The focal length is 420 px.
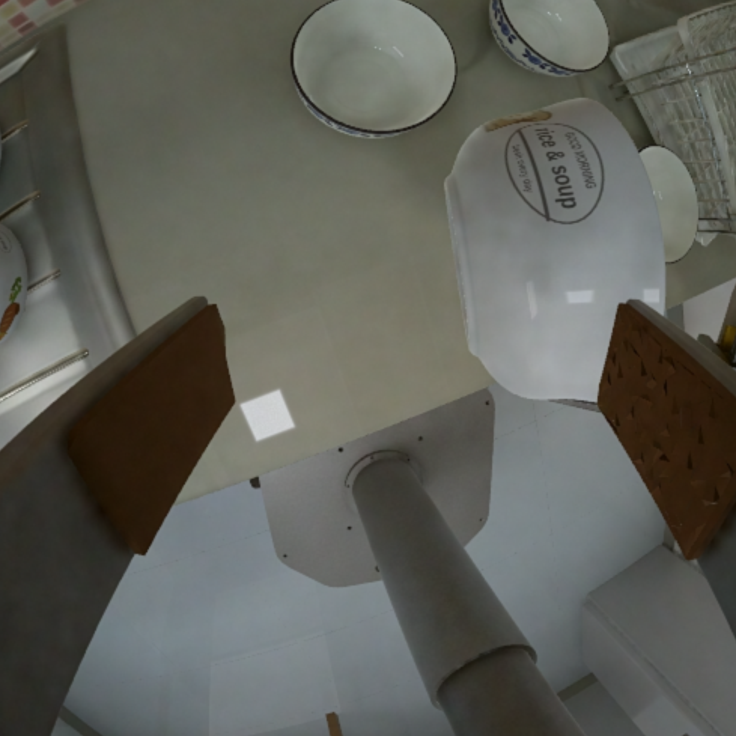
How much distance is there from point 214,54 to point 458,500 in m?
1.047

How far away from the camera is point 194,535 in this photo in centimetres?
131.0

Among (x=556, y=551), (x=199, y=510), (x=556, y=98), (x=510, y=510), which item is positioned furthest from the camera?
(x=556, y=551)

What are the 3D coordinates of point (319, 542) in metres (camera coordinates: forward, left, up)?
(0.991, 0.127, -0.433)

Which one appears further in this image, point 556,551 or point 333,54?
point 556,551

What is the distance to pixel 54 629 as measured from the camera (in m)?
0.036

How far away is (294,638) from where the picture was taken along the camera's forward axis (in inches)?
59.35

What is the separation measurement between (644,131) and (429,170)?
0.348 meters

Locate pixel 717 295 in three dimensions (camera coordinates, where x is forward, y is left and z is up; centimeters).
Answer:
(119.6, -130.9, 28.2)

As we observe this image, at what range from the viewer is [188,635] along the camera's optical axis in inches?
55.50

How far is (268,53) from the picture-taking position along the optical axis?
345mm

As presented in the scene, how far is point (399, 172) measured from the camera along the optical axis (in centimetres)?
40.4

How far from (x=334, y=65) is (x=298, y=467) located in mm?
791

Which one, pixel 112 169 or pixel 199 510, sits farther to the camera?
pixel 199 510

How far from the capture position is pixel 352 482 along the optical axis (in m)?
0.954

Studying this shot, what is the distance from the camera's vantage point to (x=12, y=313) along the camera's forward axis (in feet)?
1.124

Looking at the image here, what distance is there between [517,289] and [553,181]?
37 millimetres
